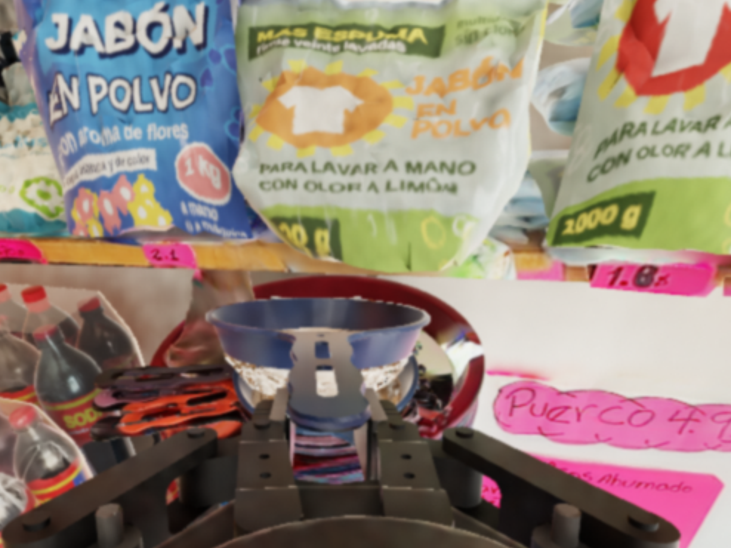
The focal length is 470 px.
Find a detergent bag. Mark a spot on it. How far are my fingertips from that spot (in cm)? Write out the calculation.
Where the fingertips would meet: pixel (325, 418), depth ≈ 17.9 cm
Detergent bag: pixel (415, 108), depth ≈ 25.6 cm
Forward = object depth - fingertip depth = 25.6 - 17.9 = 7.7 cm
Right of the fingertips ≈ 5.1 cm
Down from the fingertips ≈ -15.3 cm
Total distance = sqrt(forward^2 + right^2 + down^2) = sqrt(7.7^2 + 5.1^2 + (-15.3)^2) = 17.9 cm
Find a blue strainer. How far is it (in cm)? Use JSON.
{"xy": [318, 333], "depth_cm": 24.9}
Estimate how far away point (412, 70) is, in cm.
26.0
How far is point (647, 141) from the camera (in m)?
0.246
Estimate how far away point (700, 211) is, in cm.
25.4
